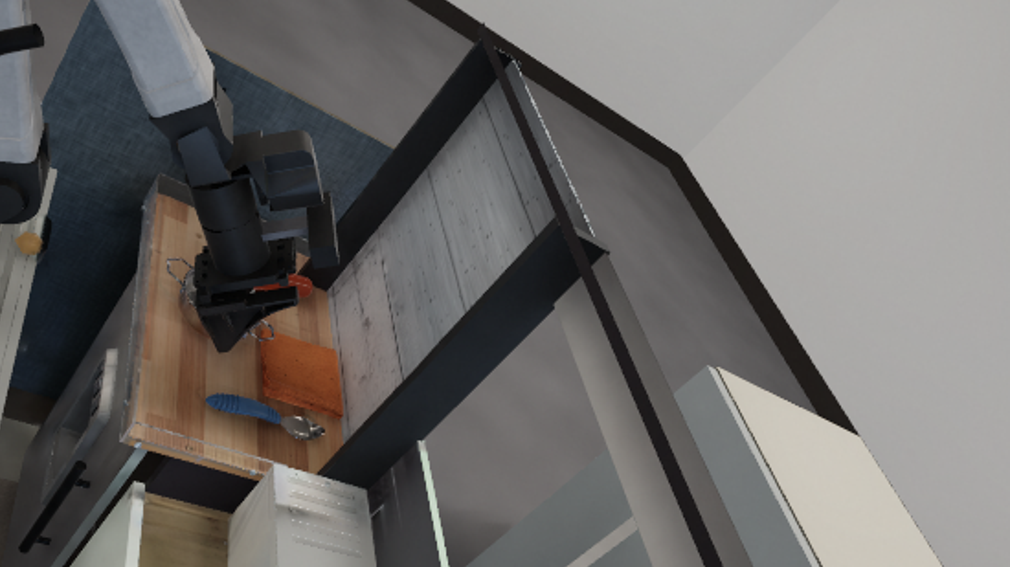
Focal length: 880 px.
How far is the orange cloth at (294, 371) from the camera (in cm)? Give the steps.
Actual size ≈ 9.6 cm
Edges: (262, 362), (339, 385)
Size in the image = √((339 - 262)² + (385 - 362)²) = 80 px
Depth = focal length × actual size / size in the image = 880 × 9.6 / 80 = 105.6 cm
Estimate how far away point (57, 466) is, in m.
1.068
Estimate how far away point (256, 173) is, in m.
0.800
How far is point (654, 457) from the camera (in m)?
0.626
